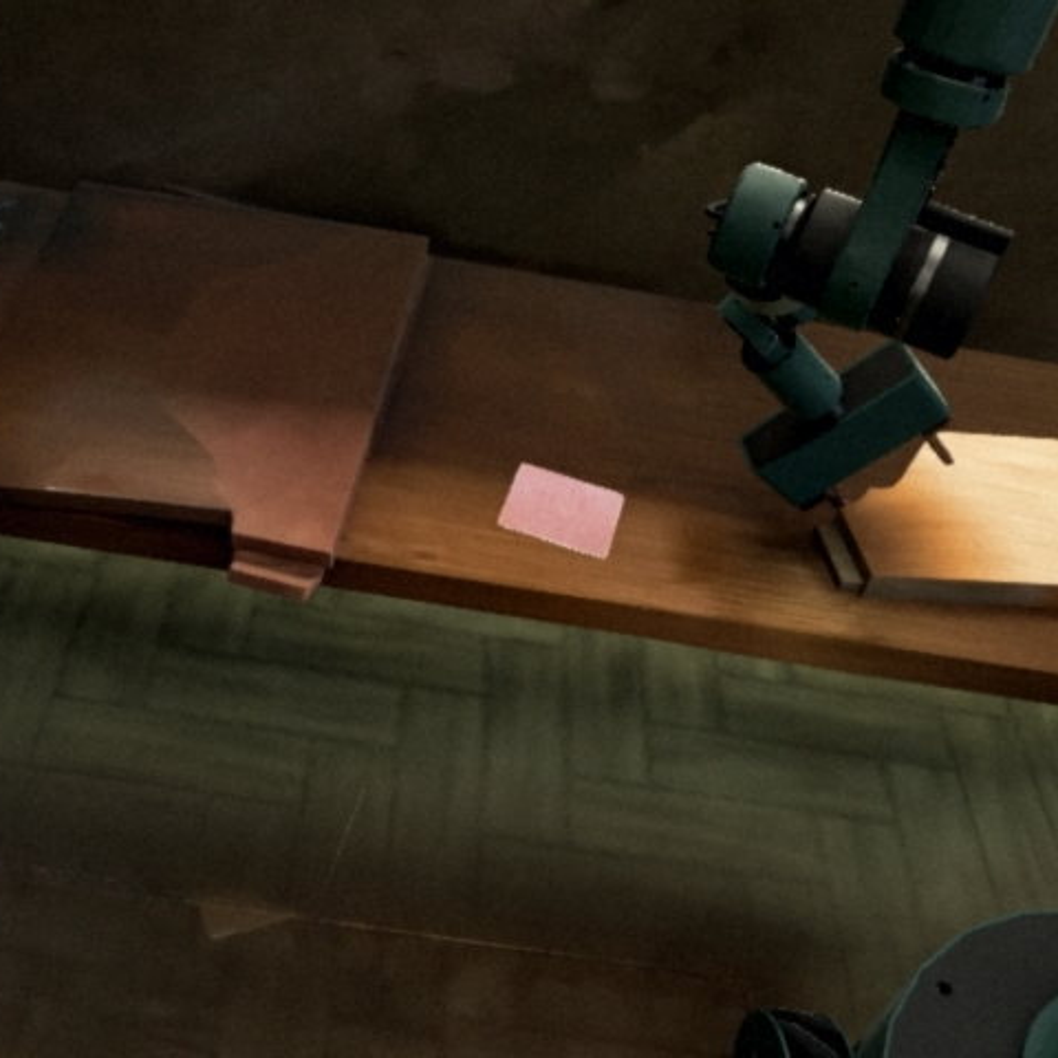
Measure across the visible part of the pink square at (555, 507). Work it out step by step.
Physical size ≈ 9.7 cm
Edges: (509, 493), (614, 527)
Size in the image = √((614 - 509)² + (527 - 493)²) = 110 px
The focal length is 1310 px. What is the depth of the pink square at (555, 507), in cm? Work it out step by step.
Distance from the camera = focal length · physical size / size in the image = 1310 · 9.7 / 110 = 115.5 cm
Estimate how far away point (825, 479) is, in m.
1.117
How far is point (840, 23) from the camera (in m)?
1.244
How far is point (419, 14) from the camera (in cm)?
126.3
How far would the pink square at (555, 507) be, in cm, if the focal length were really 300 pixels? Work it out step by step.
Distance from the camera = focal length · physical size / size in the image = 300 · 9.7 / 110 = 26.5 cm
